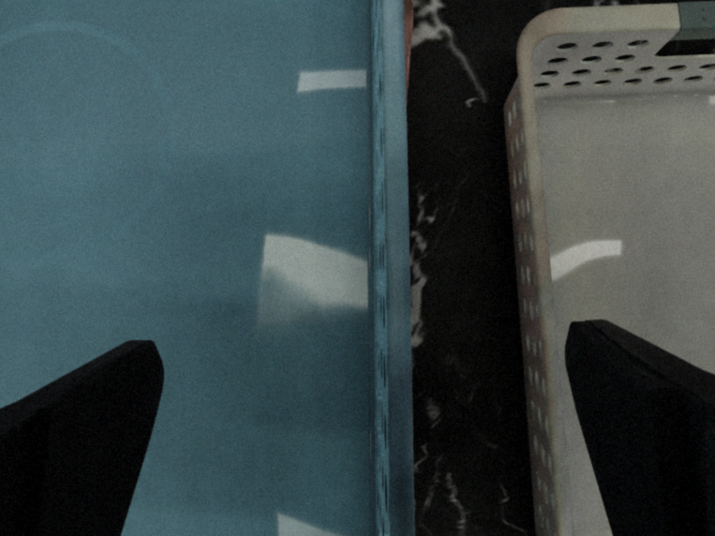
Robot, how far are your fingertips from the point at <263, 440>? Tell me briefly.
Answer:
120 millimetres away.
The point at <80, 232>, left or right of the fingertips, and how much? Answer in a sentence.
Answer:
That's 107 millimetres left.
What is the forward (approach-axis) distance from the jaw tips to the point at <80, 232>? Tell me briefly.
Answer:
Looks like 83 millimetres.
